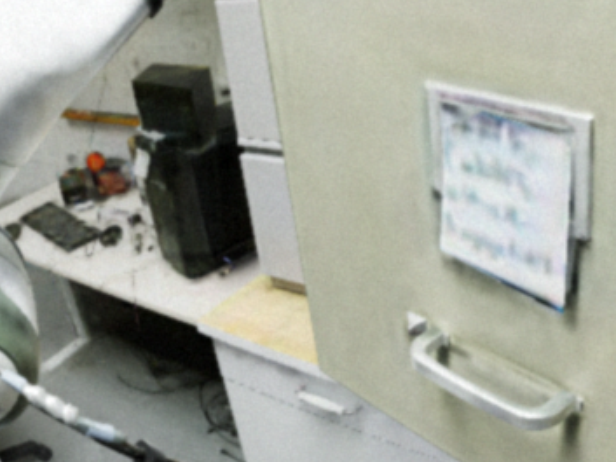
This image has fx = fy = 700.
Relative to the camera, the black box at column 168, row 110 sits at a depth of 1.768 m.
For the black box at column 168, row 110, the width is 0.222 m.
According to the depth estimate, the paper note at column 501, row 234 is 0.304 m from the camera.
